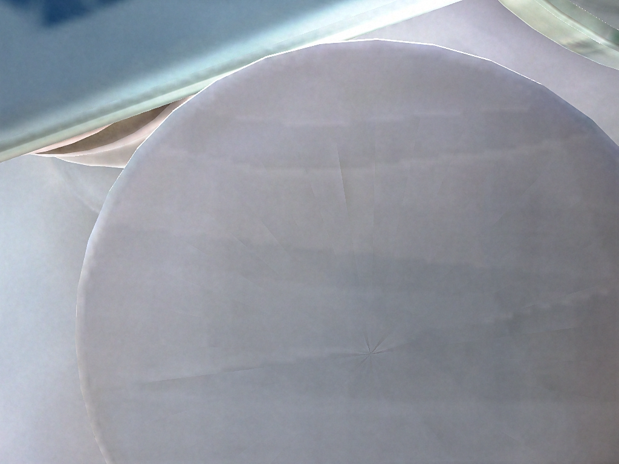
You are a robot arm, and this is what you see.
Where along the depth axis is pixel (243, 325), counting from the camera? -> About 6.1 centimeters
depth from camera for pixel (437, 372) -> About 6.0 centimeters
Identify the one closer to the camera: pixel (318, 359) or pixel (307, 23). -> Pixel (318, 359)
